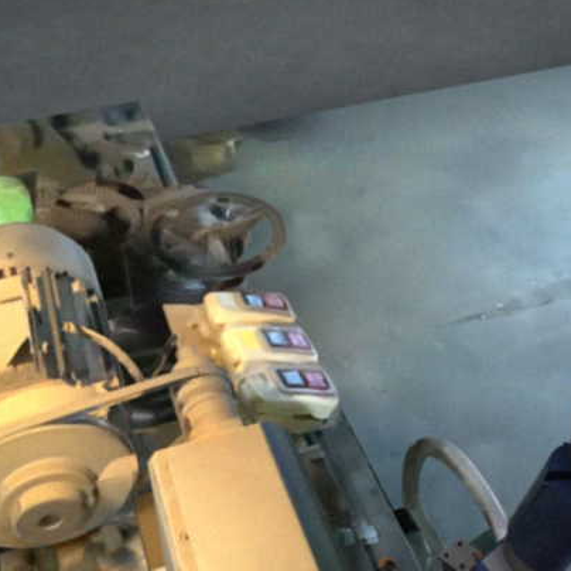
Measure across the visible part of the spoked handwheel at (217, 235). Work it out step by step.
Real span ≈ 24.5 cm
Edge pixels: (148, 235), (285, 235)
Span in the image = 285 - 148 = 137 px
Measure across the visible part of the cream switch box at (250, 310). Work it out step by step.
Real span ≈ 9.5 cm
Edge pixels: (206, 320), (288, 303)
Span in the image = √((288 - 206)² + (320 - 303)²) = 84 px
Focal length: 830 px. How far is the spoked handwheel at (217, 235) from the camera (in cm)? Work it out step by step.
Depth = focal length · real span / span in the image = 830 · 24.5 / 137 = 148.4 cm
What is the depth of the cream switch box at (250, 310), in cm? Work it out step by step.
Depth = focal length · real span / span in the image = 830 · 9.5 / 84 = 93.9 cm
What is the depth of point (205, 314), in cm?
95.9
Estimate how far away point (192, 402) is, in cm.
72.5
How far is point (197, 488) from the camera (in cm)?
63.9
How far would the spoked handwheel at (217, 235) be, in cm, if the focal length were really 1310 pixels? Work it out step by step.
Depth = focal length · real span / span in the image = 1310 · 24.5 / 137 = 234.3 cm
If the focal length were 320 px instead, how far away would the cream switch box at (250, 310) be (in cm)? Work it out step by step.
Depth = focal length · real span / span in the image = 320 · 9.5 / 84 = 36.2 cm
